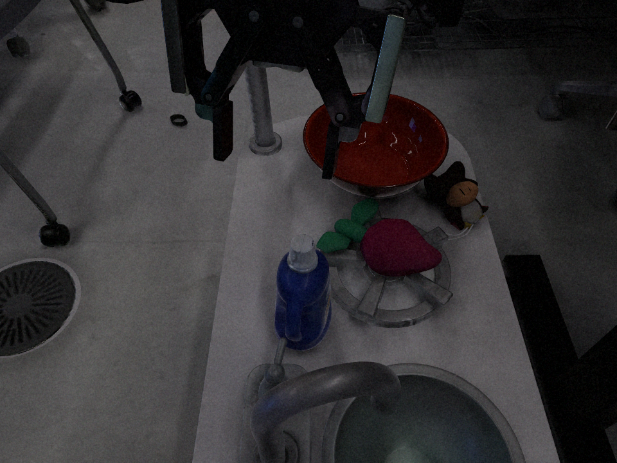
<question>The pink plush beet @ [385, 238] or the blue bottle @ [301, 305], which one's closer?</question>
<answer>the blue bottle</answer>
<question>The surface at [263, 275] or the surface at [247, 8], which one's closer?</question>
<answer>the surface at [247, 8]</answer>
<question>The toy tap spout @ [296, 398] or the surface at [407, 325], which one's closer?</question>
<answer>the toy tap spout @ [296, 398]</answer>
